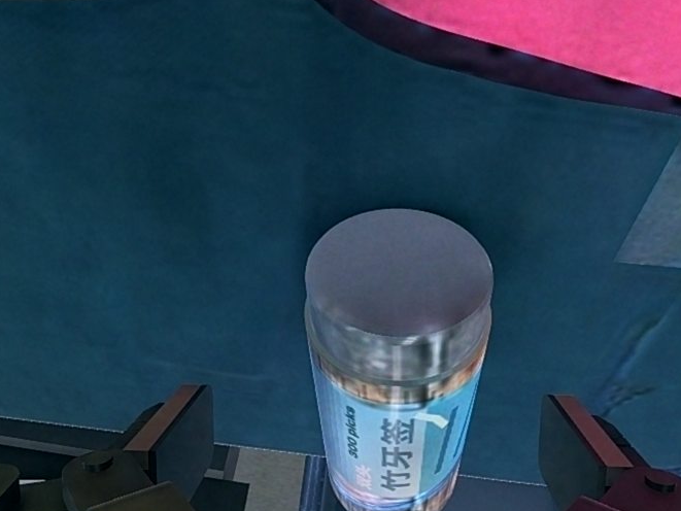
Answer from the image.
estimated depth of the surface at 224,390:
24.9 centimeters.
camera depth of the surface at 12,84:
15.4 centimeters.
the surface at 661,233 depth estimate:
16.8 centimeters.
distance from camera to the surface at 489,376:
22.5 centimeters.
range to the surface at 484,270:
14.6 centimeters.
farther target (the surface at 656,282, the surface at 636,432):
The surface at 636,432.
